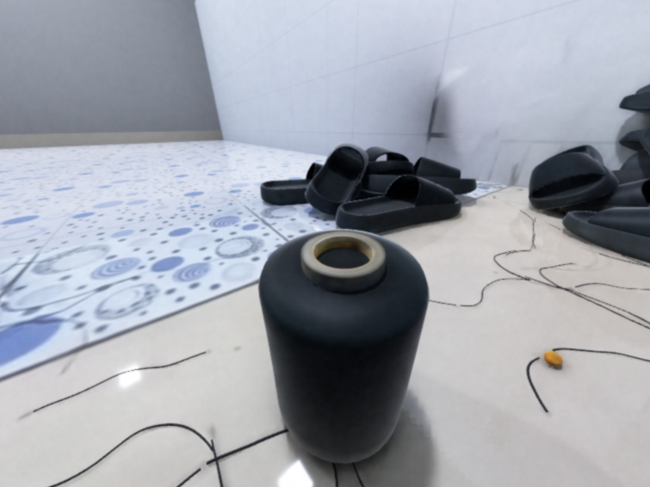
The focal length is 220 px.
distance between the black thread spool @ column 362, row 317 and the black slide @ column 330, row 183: 382 millimeters
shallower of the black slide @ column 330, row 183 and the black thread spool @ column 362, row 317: the black thread spool
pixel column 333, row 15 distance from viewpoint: 957 millimeters
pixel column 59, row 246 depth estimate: 322 millimeters
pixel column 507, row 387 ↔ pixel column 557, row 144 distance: 672 millimeters
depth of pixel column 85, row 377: 151 millimeters
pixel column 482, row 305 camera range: 209 millimeters
